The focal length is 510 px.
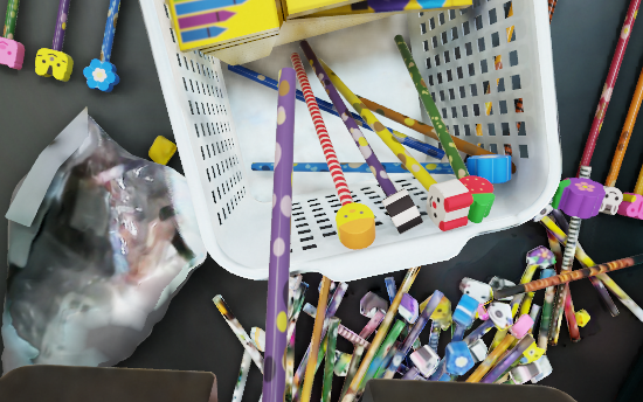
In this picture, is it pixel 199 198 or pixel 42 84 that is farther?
pixel 42 84

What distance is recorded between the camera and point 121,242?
0.379m

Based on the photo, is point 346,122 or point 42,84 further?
point 42,84

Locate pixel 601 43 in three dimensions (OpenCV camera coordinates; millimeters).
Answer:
(229, -129, 444)

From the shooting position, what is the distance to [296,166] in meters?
0.379

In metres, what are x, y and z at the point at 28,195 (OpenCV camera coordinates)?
(-0.215, -0.004, 0.361)

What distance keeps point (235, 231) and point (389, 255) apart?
93 mm

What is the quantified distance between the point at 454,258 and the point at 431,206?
7.55 inches

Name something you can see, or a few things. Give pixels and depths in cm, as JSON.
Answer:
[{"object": "red striped pencil", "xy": [363, 234], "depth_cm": 26.0}, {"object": "purple pencil", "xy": [284, 105], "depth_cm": 19.3}, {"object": "yellow pencil", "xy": [450, 210], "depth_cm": 26.3}]

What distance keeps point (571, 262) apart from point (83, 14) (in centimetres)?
43.9

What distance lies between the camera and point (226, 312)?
0.407 metres

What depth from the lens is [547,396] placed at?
0.047m

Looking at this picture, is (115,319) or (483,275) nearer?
(115,319)

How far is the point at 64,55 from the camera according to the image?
1.199ft

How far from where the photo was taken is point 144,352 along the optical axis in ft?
1.366

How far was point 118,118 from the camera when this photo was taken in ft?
1.288

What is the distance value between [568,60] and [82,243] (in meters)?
0.418

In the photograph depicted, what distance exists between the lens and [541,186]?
27.7 centimetres
